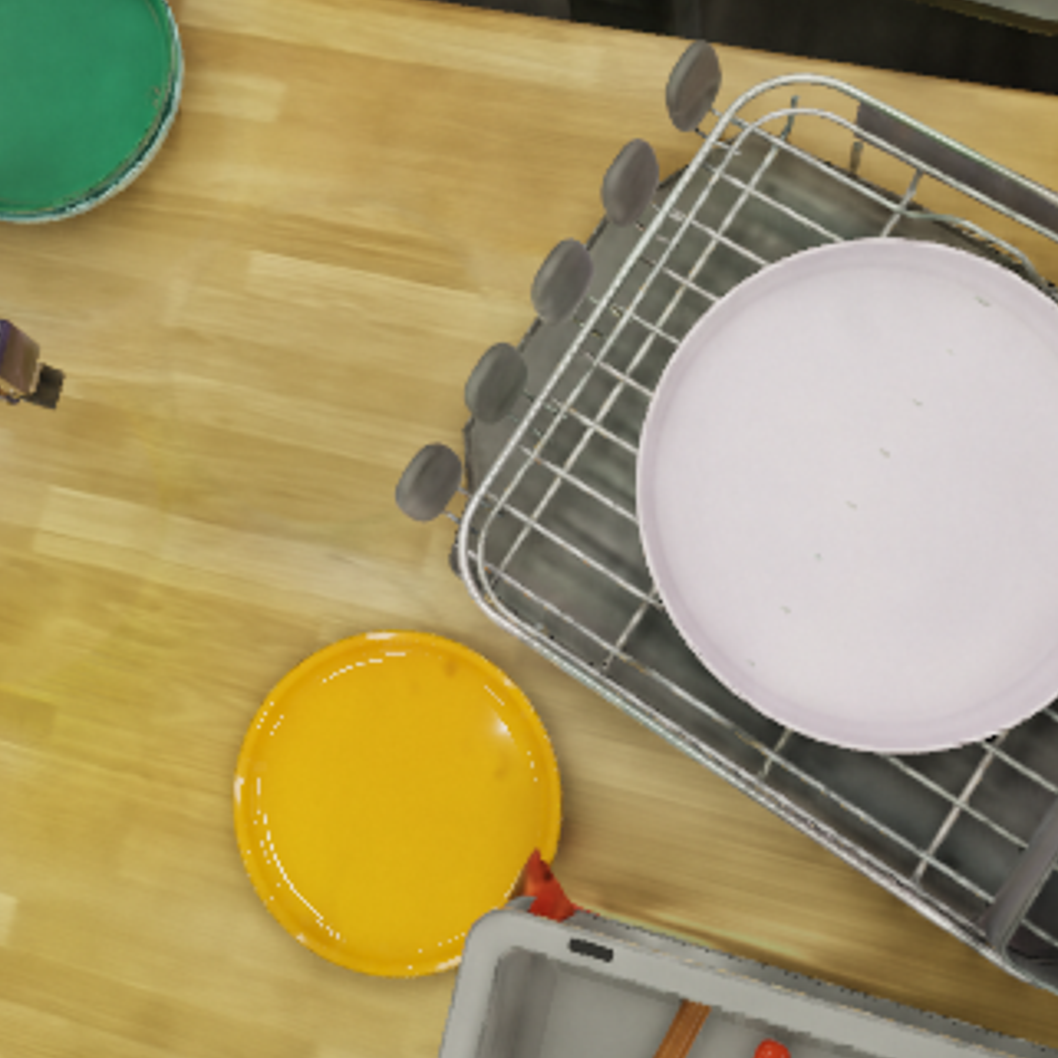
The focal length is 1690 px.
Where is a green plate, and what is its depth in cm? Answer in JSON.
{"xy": [64, 60], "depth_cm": 104.2}
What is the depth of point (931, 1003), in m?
0.840
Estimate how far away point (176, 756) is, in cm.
94.5
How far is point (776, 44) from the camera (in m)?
1.726
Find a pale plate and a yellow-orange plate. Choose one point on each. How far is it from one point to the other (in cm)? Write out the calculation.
Pale plate: at (980, 538), depth ≈ 82.3 cm
Yellow-orange plate: at (380, 868), depth ≈ 90.5 cm
Difference across the image ≈ 34.5 cm
Depth difference = 90.5 - 82.3 = 8.2 cm
Total distance = √(difference across the image² + depth difference²) = √(34.5² + 8.2²) = 35.5 cm
